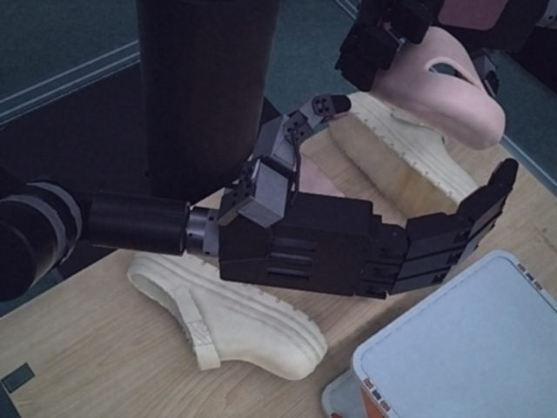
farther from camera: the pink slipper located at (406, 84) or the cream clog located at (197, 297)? The cream clog
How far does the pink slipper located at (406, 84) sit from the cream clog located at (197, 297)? 0.357 metres
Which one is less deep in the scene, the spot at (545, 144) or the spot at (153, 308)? The spot at (153, 308)
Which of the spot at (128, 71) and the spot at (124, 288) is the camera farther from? The spot at (128, 71)
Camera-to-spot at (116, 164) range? 1.206 metres
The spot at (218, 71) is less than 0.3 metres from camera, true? No
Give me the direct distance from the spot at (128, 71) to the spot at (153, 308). 0.655 metres
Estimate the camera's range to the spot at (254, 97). 0.829 metres
